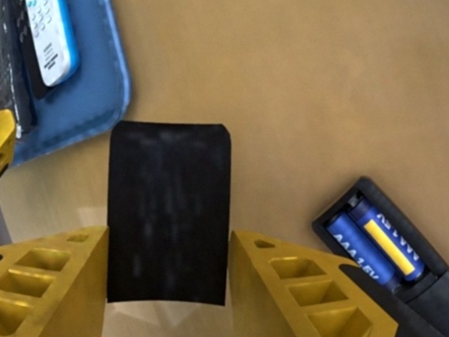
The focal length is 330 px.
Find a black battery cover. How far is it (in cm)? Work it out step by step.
Location: (175, 227)
Edges: (107, 211), (229, 214)
Span in pixels = sqrt((229 - 107)**2 + (214 - 211)**2) = 122 px
Real span ~ 3.6 cm
Distance from the camera = focal length * real span / span in pixels = 330 * 3.6 / 122 = 9.7 cm
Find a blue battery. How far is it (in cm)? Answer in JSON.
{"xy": [356, 239], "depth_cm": 11.6}
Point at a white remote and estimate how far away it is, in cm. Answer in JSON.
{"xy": [53, 49], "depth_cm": 22.5}
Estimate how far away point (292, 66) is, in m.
0.136
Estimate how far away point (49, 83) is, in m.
0.235
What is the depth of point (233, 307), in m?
0.086
